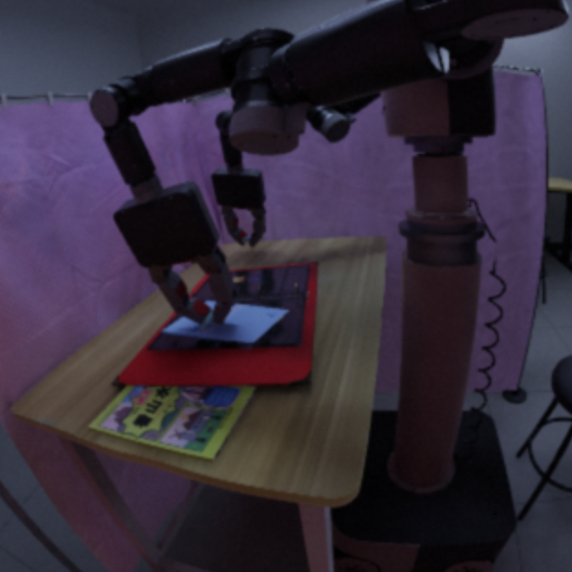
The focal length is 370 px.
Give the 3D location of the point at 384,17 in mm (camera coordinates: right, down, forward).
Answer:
(76, -206, 223)

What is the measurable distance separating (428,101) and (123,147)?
1.407 feet

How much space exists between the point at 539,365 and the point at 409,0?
185.9 cm

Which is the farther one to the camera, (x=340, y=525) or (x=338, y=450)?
(x=340, y=525)

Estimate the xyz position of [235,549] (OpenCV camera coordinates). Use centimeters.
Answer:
(-15.0, 80.3, 91.7)

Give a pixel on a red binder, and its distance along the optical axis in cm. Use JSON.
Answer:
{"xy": [153, 367], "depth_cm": 57.2}

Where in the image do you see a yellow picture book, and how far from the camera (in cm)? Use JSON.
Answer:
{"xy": [200, 420], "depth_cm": 44.5}

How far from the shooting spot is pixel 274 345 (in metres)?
0.595

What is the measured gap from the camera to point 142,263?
584 mm

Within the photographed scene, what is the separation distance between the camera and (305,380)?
493 mm

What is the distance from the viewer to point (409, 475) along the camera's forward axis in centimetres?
79.8

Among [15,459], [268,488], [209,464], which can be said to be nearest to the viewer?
[268,488]

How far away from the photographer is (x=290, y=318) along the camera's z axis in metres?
0.677

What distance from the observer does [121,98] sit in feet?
1.374

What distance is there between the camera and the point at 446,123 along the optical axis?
46.6cm

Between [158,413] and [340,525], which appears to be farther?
[340,525]

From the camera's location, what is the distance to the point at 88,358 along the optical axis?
647 millimetres

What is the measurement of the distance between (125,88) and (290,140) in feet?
0.866

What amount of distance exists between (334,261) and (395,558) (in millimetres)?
795
